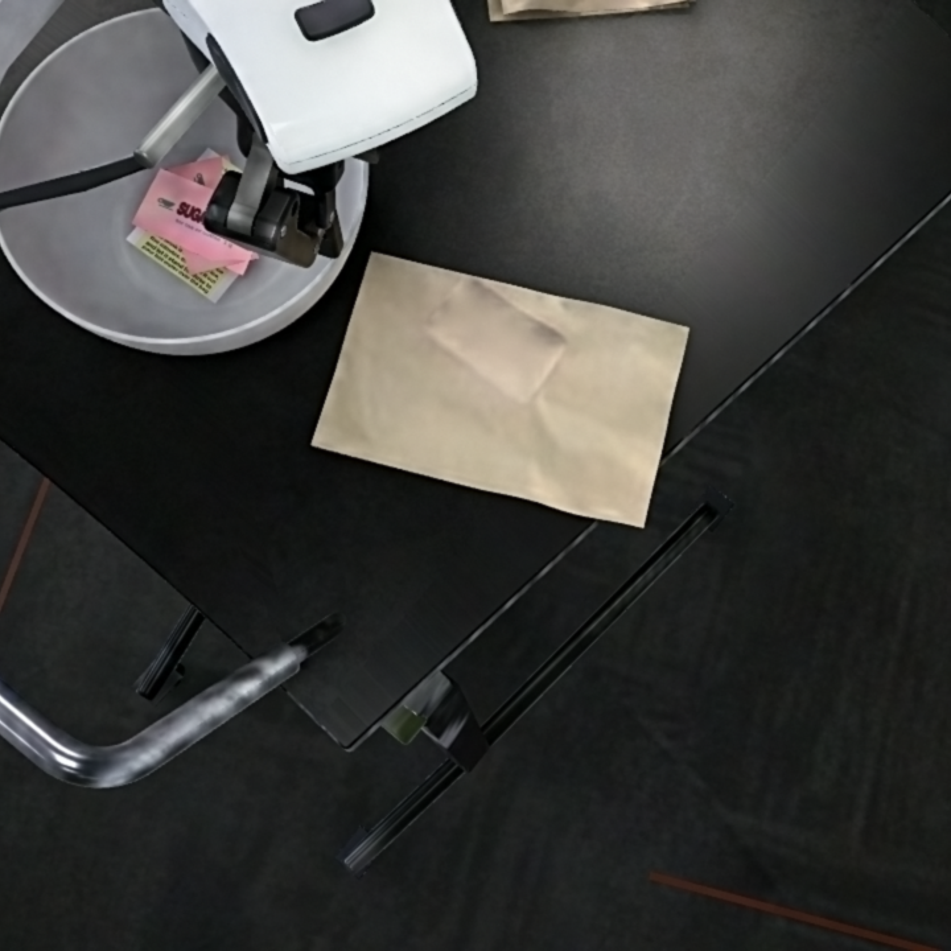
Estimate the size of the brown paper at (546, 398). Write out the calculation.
Real span ≈ 16.4 cm
Edges: (342, 346), (666, 429)
Span in the image = √((666 - 342)² + (429 - 346)²) = 334 px
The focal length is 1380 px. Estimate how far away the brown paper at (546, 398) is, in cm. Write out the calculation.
Depth = focal length × real span / span in the image = 1380 × 16.4 / 334 = 67.8 cm
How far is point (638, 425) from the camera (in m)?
0.674
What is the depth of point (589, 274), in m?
0.696
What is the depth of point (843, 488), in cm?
168.6
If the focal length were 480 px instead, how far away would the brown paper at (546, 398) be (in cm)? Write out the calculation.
Depth = focal length × real span / span in the image = 480 × 16.4 / 334 = 23.6 cm
